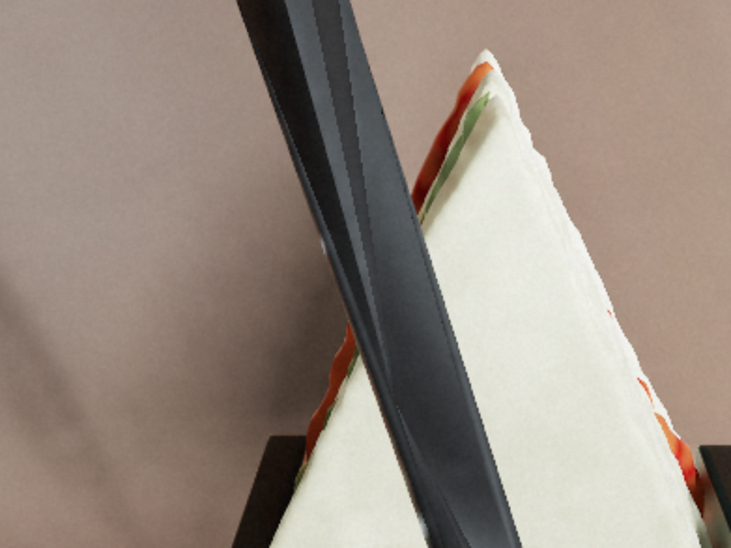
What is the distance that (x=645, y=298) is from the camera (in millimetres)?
213

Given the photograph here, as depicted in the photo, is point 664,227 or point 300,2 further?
point 664,227

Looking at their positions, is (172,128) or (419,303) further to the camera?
(172,128)

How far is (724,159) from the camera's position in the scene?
0.651 feet

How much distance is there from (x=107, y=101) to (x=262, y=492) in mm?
99

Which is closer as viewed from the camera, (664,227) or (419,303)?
(419,303)

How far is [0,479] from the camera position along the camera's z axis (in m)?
0.25

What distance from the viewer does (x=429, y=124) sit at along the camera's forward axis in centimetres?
20.3

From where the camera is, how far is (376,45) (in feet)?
0.65

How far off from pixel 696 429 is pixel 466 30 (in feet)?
0.36

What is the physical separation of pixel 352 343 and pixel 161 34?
8.8 cm

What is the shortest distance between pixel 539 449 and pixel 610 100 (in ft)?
0.33

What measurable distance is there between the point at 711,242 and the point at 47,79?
145 mm

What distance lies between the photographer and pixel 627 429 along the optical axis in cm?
11.8

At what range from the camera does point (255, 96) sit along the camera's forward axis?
0.675 ft

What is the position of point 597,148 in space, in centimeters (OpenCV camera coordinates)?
(4.9, -2.7, 20.1)

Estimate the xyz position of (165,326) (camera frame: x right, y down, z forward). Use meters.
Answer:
(-0.045, 0.012, 0.229)

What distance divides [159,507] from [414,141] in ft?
0.38

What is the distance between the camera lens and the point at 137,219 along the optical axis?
0.22 metres

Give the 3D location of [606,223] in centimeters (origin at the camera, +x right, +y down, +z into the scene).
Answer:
(5.3, -1.1, 20.7)

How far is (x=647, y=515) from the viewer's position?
0.397 feet
